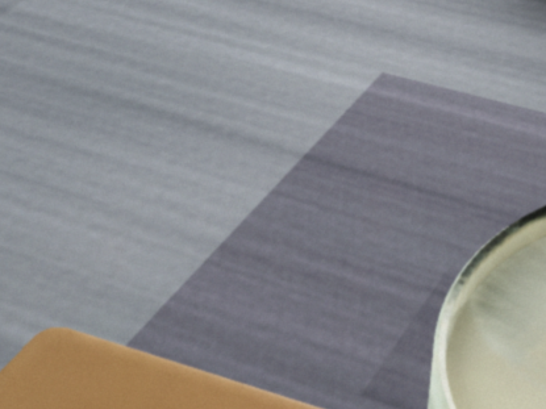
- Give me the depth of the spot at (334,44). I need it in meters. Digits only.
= 2.040
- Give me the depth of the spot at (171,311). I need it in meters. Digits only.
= 1.544
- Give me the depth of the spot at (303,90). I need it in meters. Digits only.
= 1.932
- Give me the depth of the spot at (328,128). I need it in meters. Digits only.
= 1.841
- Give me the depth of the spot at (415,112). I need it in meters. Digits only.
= 1.857
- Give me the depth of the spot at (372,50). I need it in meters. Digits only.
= 2.014
